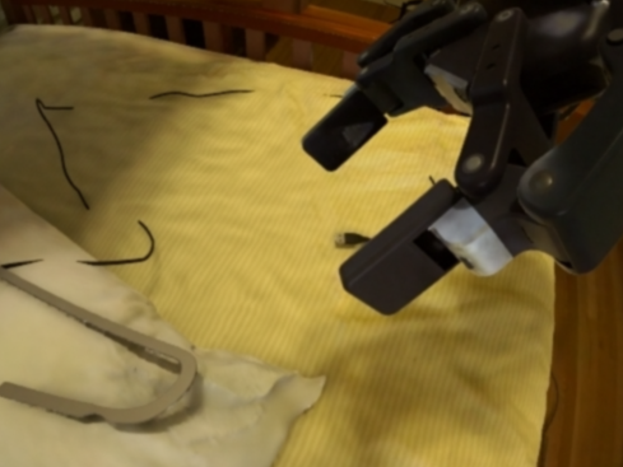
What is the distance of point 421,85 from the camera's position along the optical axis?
0.478 ft

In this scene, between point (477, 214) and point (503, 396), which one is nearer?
point (477, 214)

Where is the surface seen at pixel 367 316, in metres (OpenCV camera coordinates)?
(0.064, 0.097, 0.431)

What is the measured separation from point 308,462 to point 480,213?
0.347 metres

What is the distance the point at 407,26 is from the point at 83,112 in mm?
602

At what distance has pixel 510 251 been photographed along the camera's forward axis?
0.257ft

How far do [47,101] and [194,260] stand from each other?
1.512ft

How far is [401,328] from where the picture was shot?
0.418 m

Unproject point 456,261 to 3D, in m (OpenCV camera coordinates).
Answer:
(0.038, 0.008, 0.094)

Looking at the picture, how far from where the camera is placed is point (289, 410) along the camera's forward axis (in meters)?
0.342

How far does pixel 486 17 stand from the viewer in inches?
4.30

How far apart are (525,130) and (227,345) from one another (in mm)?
379

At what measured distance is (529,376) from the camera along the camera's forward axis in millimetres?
389

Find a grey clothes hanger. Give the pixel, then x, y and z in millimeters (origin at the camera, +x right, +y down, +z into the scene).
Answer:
(61, 304), at (-190, 57, 242)

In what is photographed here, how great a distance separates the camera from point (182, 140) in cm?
54.2

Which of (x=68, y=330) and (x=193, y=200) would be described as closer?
(x=68, y=330)

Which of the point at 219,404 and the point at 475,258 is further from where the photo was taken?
the point at 219,404

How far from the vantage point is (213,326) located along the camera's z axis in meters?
0.409
